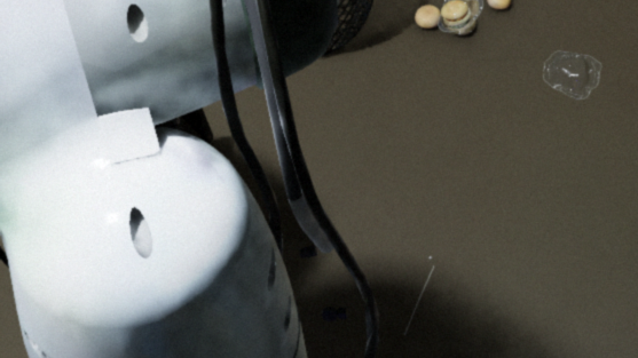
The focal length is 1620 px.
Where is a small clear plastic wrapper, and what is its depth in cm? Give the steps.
Position in the image: (574, 80)
Edges: (562, 91), (581, 53)
Size in the image = sqrt((581 - 562)**2 + (91 - 53)**2) = 42 px
Actual size ~ 3.6 cm
Depth = focal length * actual size / size in the image = 1620 * 3.6 / 42 = 138.9 cm
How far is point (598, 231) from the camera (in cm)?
129.4
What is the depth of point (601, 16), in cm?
142.9
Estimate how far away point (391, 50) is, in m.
1.413
